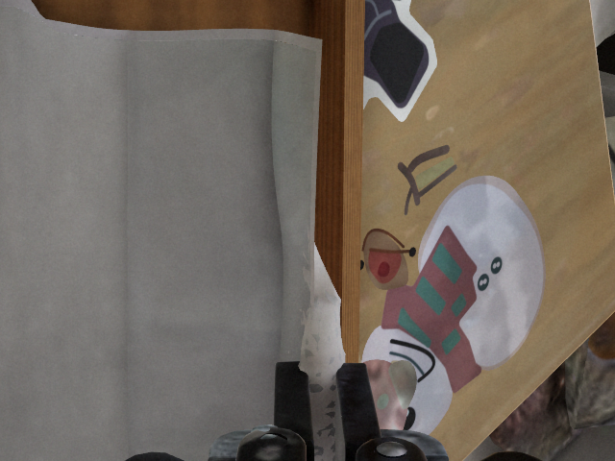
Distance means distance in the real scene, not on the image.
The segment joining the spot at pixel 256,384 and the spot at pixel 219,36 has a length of 86 mm.
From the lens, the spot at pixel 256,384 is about 211 mm away.
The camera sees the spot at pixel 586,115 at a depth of 388 mm.
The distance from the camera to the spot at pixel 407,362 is 340 mm.
